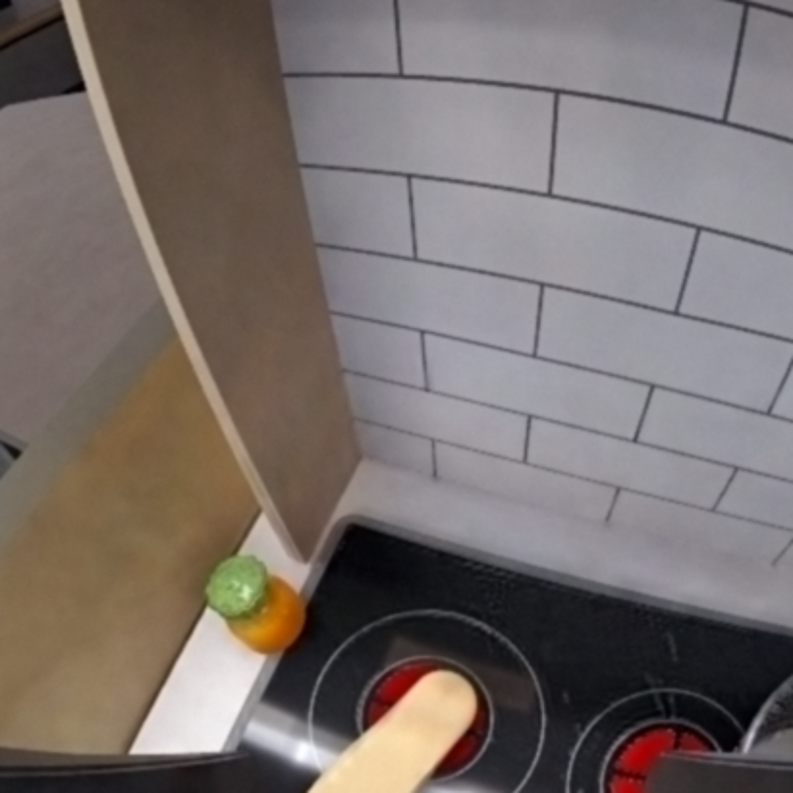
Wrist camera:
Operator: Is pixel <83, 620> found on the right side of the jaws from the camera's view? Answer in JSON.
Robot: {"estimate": false}
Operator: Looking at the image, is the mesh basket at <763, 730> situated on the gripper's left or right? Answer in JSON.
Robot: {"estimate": "right"}
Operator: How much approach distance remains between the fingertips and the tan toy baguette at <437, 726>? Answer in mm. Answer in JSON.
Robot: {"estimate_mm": 124}
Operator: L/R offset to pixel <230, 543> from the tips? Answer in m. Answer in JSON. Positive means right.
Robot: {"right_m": -0.120}
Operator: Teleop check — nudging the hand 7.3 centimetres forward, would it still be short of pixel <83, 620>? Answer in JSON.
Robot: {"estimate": true}
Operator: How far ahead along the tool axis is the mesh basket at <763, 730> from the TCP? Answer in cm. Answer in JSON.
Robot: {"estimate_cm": 12.3}
